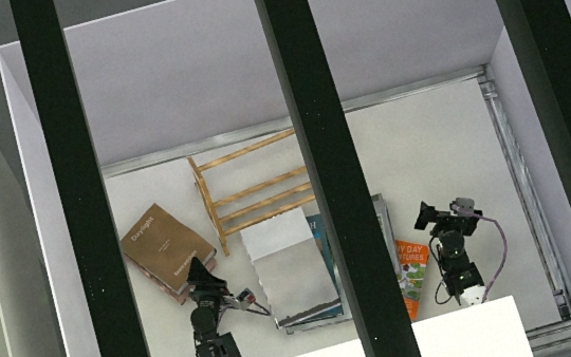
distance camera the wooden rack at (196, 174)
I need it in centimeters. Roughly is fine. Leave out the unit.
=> 375
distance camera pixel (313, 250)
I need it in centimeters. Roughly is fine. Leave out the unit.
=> 380
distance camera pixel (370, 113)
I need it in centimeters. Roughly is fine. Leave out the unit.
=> 403
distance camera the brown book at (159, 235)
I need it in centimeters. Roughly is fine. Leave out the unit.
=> 384
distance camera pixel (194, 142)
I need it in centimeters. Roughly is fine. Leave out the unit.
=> 402
